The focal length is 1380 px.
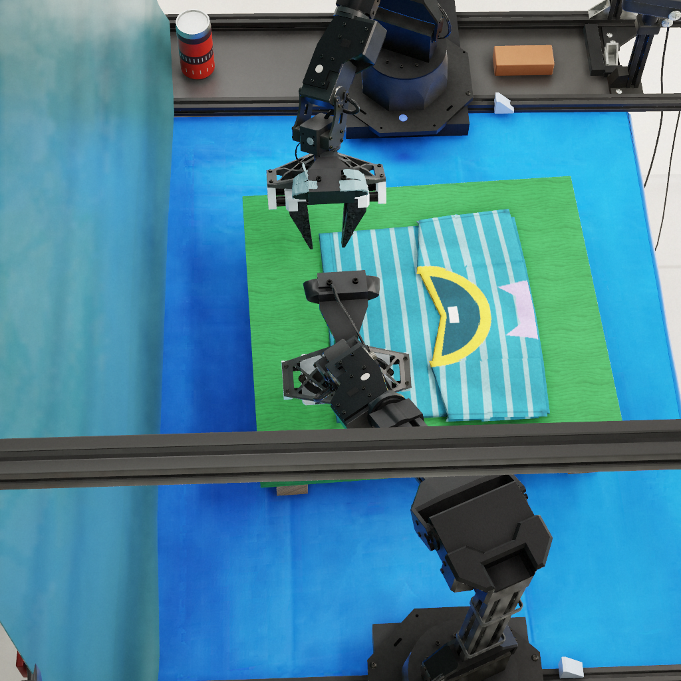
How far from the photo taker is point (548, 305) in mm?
1818

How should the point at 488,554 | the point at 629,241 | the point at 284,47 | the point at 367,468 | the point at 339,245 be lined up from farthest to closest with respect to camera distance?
the point at 284,47 → the point at 629,241 → the point at 339,245 → the point at 488,554 → the point at 367,468

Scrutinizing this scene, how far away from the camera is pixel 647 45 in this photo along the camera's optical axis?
2037 millimetres

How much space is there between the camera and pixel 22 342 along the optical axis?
3.583 feet

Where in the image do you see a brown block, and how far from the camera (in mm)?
[535, 60], 2122 mm

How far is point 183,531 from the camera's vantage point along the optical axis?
69.06 inches

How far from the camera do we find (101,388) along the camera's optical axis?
4.909 ft

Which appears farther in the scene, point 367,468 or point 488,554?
point 488,554

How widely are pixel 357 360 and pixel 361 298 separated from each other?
124 mm

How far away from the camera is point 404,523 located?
5.786 feet

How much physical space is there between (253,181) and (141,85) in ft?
0.711

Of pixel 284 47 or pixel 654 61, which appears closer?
pixel 284 47

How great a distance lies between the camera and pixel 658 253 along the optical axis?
2.860 meters

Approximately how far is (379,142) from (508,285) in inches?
14.67

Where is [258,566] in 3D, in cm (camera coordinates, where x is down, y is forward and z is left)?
(28.5, 173.1, 10.3)

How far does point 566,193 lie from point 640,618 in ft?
1.923

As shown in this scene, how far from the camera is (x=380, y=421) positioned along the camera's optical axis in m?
1.388

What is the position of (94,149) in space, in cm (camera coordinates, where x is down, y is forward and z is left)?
(-20.9, 150.6, 26.9)
